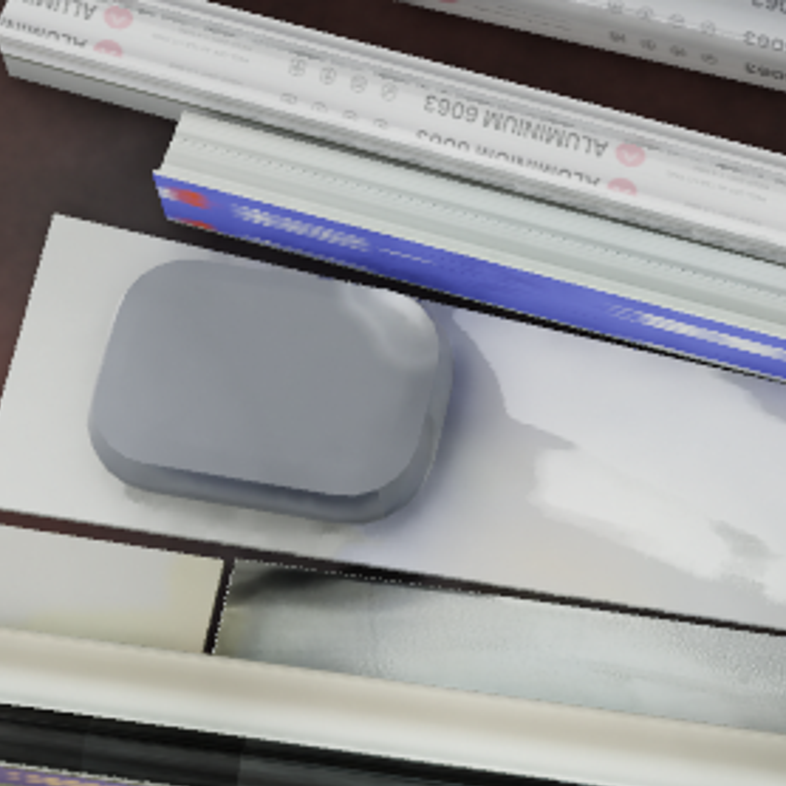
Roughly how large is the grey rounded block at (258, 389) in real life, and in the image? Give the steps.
Physical size: about 20.0 cm
Opposite edges: (99, 363), (443, 420)
Size in pixels = sqrt((443 - 99)^2 + (420 - 363)^2) = 349 px
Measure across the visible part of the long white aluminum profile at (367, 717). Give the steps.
Physical size: about 4.1 cm
Opposite edges: (363, 751), (373, 679)
Size in pixels = sqrt((373 - 363)^2 + (751 - 679)^2) = 73 px
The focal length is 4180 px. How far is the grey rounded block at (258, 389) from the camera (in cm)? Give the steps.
Distance from the camera = focal length * physical size / size in pixels = 4180 * 20.0 / 349 = 239.5 cm
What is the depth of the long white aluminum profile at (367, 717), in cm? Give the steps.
Distance from the camera = focal length * physical size / size in pixels = 4180 * 4.1 / 73 = 234.8 cm
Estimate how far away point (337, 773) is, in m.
2.31
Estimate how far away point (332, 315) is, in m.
2.39
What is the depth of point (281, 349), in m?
2.38
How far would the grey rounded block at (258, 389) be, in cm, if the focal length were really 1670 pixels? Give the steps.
Distance from the camera = focal length * physical size / size in pixels = 1670 * 20.0 / 349 = 95.7 cm
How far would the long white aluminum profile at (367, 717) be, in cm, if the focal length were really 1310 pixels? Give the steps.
Distance from the camera = focal length * physical size / size in pixels = 1310 * 4.1 / 73 = 73.6 cm
